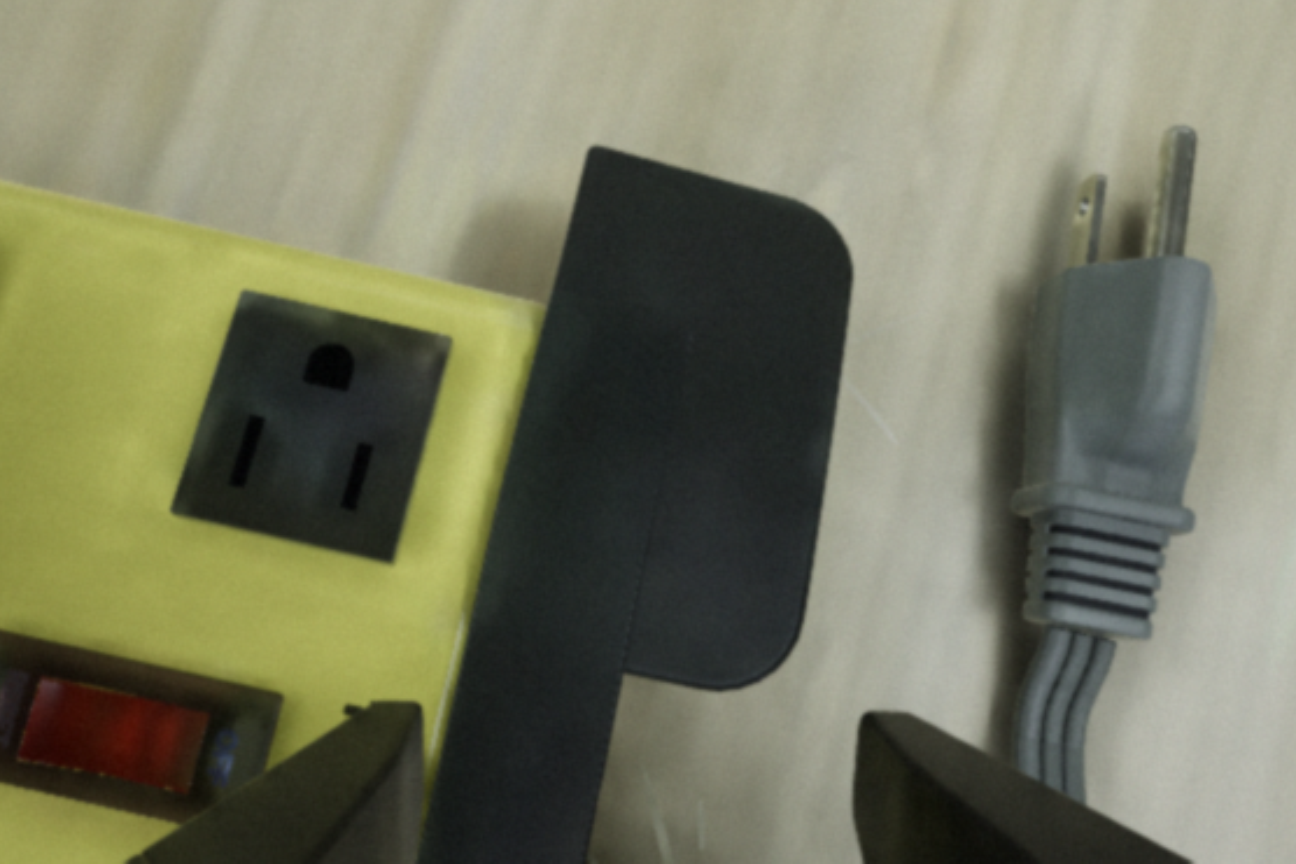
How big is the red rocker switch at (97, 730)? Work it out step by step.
True size ≈ 1.8 cm
Endpoints: (28, 717), (199, 751)
Size in the image = √((199 − 28)² + (751 − 717)²) = 174 px
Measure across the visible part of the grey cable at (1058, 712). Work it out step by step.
True size ≈ 1.0 cm
Endpoints: (1016, 704), (1088, 718)
Size in the image = √((1088 − 1016)² + (718 − 704)²) = 73 px
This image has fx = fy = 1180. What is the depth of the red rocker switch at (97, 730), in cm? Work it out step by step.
Depth = focal length × true size ÷ size in the image = 1180 × 1.8 ÷ 174 = 12.2 cm
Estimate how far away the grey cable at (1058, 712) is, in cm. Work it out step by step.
Depth = focal length × true size ÷ size in the image = 1180 × 1.0 ÷ 73 = 16.2 cm
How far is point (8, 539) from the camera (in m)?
0.132
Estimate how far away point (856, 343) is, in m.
0.181
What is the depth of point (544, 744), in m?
0.126
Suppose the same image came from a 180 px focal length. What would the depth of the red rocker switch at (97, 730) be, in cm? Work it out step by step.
Depth = focal length × true size ÷ size in the image = 180 × 1.8 ÷ 174 = 1.9 cm
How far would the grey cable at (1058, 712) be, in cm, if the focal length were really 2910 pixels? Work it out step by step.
Depth = focal length × true size ÷ size in the image = 2910 × 1.0 ÷ 73 = 39.9 cm
